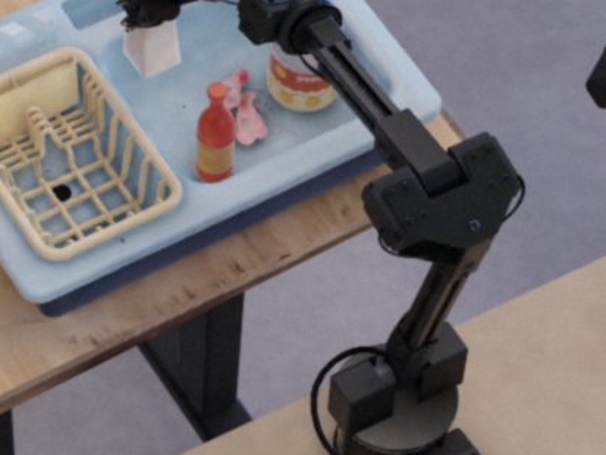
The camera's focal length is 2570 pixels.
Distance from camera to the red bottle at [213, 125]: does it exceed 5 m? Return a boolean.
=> false
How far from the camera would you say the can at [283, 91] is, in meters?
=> roughly 2.19 m
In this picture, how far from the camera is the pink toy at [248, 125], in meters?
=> roughly 2.17 m
